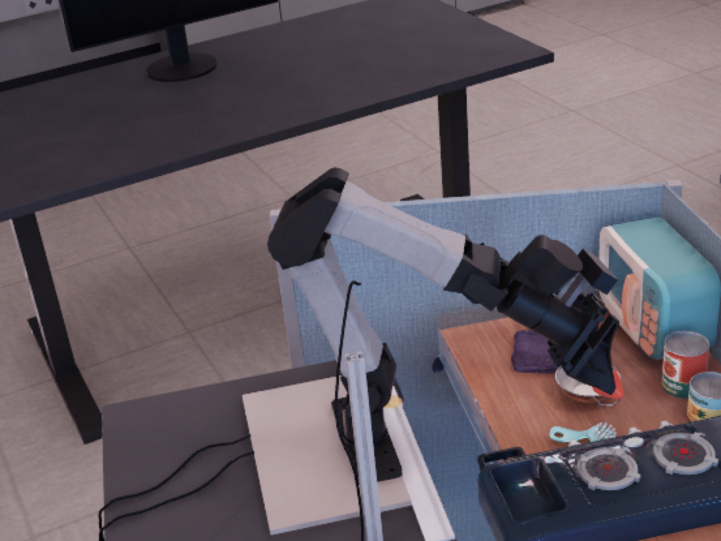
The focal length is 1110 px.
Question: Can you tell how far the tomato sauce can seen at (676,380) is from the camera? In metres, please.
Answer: 1.70 meters

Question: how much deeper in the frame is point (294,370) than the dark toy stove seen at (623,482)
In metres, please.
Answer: 0.37 meters

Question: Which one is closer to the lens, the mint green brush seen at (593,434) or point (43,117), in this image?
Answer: the mint green brush seen at (593,434)

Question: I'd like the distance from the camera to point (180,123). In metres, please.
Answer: 2.78 meters

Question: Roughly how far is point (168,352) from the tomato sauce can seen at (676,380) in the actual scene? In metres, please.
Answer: 1.83 meters

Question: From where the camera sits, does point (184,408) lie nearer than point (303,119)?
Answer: yes

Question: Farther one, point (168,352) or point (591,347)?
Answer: point (168,352)

